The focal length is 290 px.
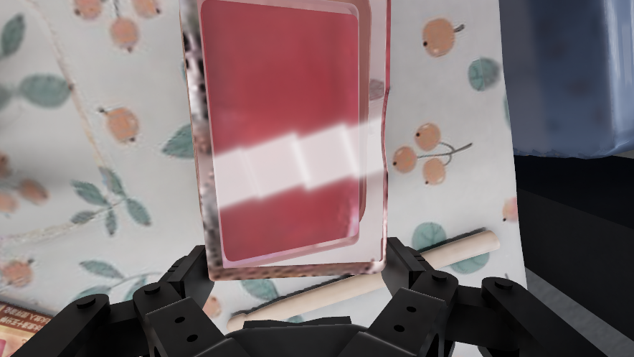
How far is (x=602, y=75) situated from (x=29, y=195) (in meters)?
0.51

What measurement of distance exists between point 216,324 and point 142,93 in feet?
0.67

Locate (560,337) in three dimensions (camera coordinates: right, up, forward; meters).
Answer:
(0.060, -0.039, 0.075)

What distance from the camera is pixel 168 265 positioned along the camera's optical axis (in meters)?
0.24

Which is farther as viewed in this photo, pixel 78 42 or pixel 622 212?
pixel 622 212

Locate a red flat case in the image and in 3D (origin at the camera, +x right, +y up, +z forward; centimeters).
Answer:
(265,188), at (-2.3, -0.4, 12.7)

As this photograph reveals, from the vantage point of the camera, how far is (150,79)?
0.666ft

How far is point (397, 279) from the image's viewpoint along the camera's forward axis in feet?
0.41

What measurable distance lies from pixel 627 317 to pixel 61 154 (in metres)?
0.56

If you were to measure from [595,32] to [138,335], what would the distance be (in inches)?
16.16

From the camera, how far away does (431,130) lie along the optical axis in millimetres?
230

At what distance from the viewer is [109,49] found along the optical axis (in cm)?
19.6

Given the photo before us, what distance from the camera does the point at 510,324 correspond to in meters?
0.09

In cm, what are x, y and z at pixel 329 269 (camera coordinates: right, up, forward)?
(0.5, -4.2, 13.7)

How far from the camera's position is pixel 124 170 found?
21.7cm

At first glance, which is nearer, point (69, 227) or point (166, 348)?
point (166, 348)

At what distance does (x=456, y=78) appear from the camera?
0.22 m

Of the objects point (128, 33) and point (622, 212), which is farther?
point (622, 212)
